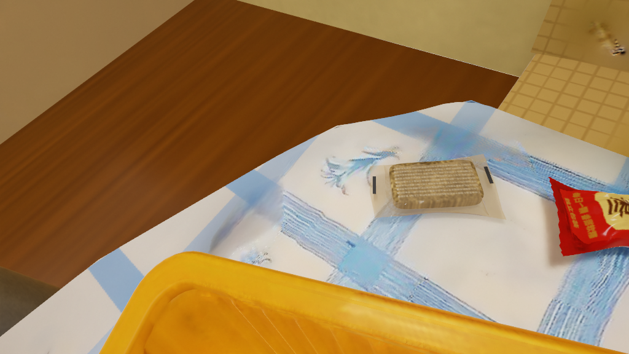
Based on this photo, what's the distance between pixel (196, 321) and the ridged rectangular snack at (420, 183)? Use centimeters. No need to be exact. Answer: 16 cm or so.
Report the depth value at the ridged rectangular snack at (420, 183). Use centimeters. No need to be exact. Answer: Approximately 24 cm.
Estimate how far from the lens pixel (425, 338) is. Use centimeters. No need to be exact. Answer: I'd say 10 cm.
Estimate the camera's range to pixel (276, 285). Use centimeters. No need to be exact. Answer: It's roughly 13 cm from the lens.
What depth would a depth sensor at the camera report for pixel (273, 352)? Use centimeters. No need to be exact. Answer: It's 15 cm away.
How far does the camera sit from pixel (287, 286)? Use centimeters. No need to be exact. Answer: That's 12 cm.
How far apart are pixel (517, 348) and pixel (287, 286) in real space, point to point? Use centimeters. No need to be exact. Answer: Close to 7 cm.
Say the depth of pixel (517, 348). Use centimeters. No need to be exact. Answer: Close to 10 cm.
